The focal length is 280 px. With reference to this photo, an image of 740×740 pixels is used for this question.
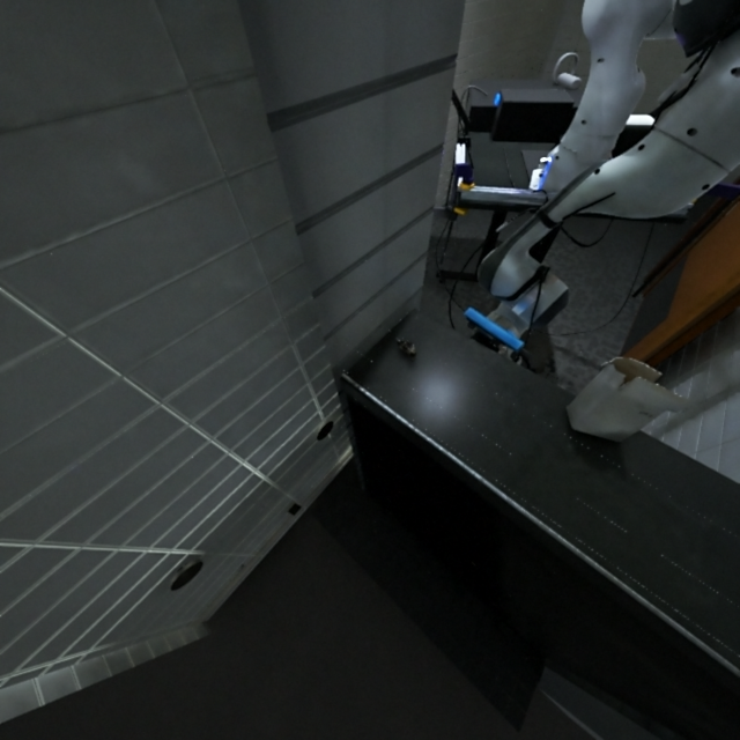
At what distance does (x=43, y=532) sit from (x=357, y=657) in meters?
1.092

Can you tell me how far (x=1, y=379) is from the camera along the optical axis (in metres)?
0.267

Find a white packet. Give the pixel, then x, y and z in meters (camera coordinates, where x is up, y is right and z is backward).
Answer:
(633, 392), at (-0.027, 0.315, -0.332)

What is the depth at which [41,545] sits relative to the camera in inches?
15.04

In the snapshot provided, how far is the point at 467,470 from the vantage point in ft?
1.218

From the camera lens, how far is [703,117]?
324 millimetres

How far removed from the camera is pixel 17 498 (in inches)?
13.05

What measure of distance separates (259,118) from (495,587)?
1.064 metres

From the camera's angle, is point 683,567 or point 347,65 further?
point 683,567

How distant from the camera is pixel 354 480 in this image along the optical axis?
1.243m

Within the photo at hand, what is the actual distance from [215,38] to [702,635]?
2.444ft

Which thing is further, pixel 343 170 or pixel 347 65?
pixel 343 170

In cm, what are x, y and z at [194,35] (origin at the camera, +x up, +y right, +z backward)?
(29.6, -15.5, -24.5)

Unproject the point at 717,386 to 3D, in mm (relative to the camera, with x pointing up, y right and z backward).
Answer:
(-57, 1175, -936)

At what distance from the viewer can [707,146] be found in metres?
0.330

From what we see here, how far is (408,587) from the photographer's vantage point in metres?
1.022

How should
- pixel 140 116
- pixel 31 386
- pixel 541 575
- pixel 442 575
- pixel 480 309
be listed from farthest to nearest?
pixel 480 309 > pixel 442 575 > pixel 541 575 > pixel 31 386 > pixel 140 116

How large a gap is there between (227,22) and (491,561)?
35.05 inches
